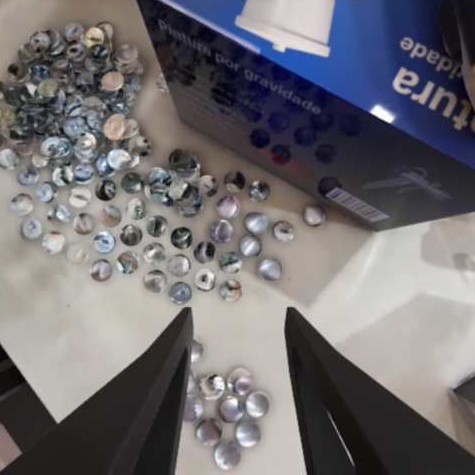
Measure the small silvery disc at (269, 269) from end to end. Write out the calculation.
Physical size ~ 2.2 cm
Edges: (261, 261), (278, 278)
Size in pixels = sqrt((278 - 261)**2 + (278 - 261)**2) = 24 px
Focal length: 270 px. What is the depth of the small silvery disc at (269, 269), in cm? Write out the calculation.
Distance from the camera = focal length * physical size / size in pixels = 270 * 2.2 / 24 = 24.8 cm
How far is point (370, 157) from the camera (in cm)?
15.3
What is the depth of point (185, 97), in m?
0.205
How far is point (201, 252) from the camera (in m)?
0.243
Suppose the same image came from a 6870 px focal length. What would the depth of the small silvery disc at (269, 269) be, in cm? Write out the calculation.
Distance from the camera = focal length * physical size / size in pixels = 6870 * 2.2 / 24 = 629.8 cm
